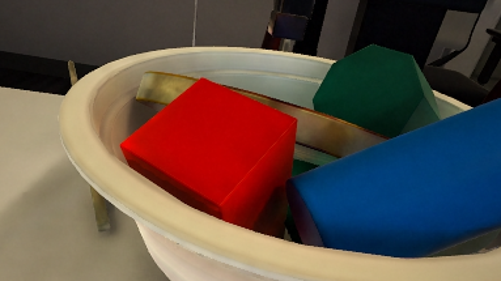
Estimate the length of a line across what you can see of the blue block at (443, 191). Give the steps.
Actual span ≈ 2.8 cm
Edges: (419, 128), (463, 242)
Span in the image = √((463 - 419)² + (242 - 128)²) = 122 px
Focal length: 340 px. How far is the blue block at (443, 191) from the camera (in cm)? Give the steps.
Distance = focal length · actual span / span in the image = 340 · 2.8 / 122 = 7.8 cm
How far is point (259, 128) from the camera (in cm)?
7.7
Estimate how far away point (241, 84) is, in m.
0.17
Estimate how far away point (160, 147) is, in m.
0.08
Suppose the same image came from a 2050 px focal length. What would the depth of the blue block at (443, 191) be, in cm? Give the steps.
Distance = focal length · actual span / span in the image = 2050 · 2.8 / 122 = 47.0 cm
